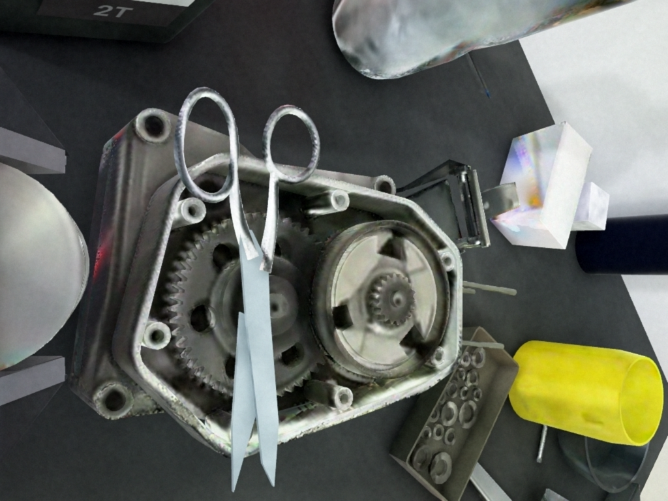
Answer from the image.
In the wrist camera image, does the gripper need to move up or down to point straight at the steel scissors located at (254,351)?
down
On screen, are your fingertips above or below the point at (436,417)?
above
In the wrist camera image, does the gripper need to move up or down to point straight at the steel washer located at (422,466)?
down
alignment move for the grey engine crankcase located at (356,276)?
84 mm right and 7 mm down
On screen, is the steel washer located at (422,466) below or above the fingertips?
below
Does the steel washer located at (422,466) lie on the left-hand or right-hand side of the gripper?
right
